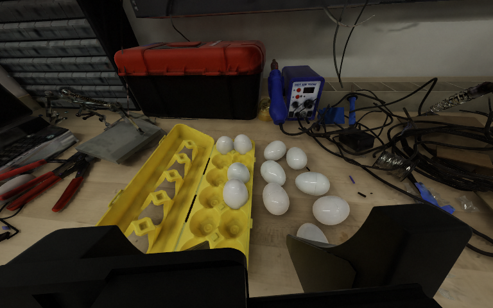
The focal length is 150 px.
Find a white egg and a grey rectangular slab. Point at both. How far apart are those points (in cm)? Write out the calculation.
White egg: at (237, 197), depth ≈ 25.0 cm
Grey rectangular slab: at (116, 141), depth ≈ 40.7 cm
Difference in the image plane ≈ 35.1 cm
Depth difference = 40.7 - 25.0 = 15.7 cm
Distance = √(difference in the image plane² + depth difference²) = √(35.1² + 15.7²) = 38.5 cm
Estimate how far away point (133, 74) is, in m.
0.47
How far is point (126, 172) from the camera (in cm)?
37.3
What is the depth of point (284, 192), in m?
0.27
